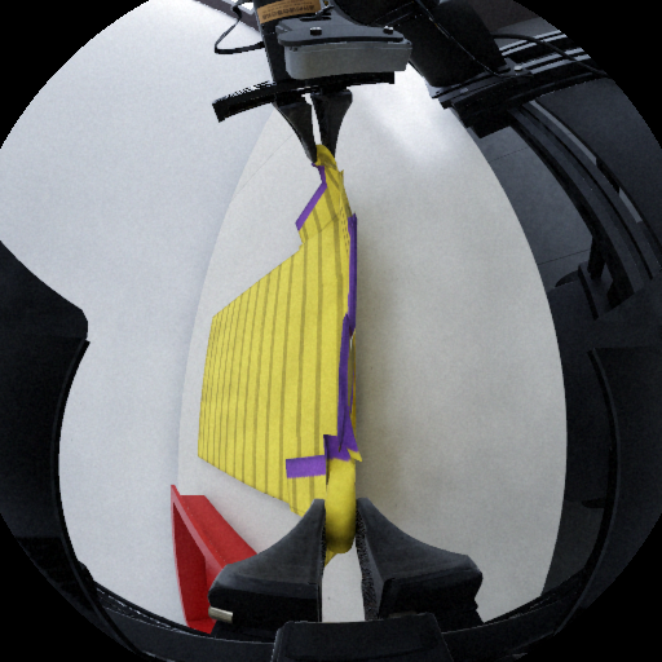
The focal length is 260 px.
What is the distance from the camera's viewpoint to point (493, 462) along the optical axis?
0.366 ft

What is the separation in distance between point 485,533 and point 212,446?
382mm

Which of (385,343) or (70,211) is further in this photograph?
(70,211)

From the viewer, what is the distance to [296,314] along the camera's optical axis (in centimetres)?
27.3

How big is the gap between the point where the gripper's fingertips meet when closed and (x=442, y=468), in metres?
0.07

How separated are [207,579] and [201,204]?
3.241 feet

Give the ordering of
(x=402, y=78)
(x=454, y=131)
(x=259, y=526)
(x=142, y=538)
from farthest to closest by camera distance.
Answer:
1. (x=142, y=538)
2. (x=402, y=78)
3. (x=259, y=526)
4. (x=454, y=131)

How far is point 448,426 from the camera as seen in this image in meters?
0.14

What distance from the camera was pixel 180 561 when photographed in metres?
0.28

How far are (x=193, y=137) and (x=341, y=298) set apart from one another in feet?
3.26

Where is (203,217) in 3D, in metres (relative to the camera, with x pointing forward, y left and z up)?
(0.701, 0.402, 0.357)

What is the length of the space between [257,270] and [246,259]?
0.08 meters

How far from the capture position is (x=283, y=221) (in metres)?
0.38

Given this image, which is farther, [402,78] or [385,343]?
[402,78]

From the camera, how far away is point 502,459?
10.8 cm

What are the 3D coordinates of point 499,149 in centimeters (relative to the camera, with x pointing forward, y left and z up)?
(84.8, -81.1, 87.3)

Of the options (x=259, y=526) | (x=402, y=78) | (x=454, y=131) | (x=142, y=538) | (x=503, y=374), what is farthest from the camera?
(x=142, y=538)

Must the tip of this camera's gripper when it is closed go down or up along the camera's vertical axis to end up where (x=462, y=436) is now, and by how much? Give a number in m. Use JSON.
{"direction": "up", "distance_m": 0.022}

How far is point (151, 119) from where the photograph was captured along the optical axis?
56.4 cm

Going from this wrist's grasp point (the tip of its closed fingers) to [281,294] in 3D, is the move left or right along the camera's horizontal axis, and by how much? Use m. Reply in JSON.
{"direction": "left", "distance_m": 0.065}

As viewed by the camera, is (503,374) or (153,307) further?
(153,307)

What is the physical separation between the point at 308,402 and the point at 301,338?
65 mm

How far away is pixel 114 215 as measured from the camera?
487 mm

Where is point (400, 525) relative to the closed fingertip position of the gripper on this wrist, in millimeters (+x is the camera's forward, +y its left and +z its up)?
(36, -42, -46)

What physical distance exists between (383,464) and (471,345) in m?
0.10

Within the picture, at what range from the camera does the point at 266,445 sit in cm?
25.2

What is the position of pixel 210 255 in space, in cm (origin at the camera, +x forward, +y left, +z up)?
(70.2, 36.3, 22.7)
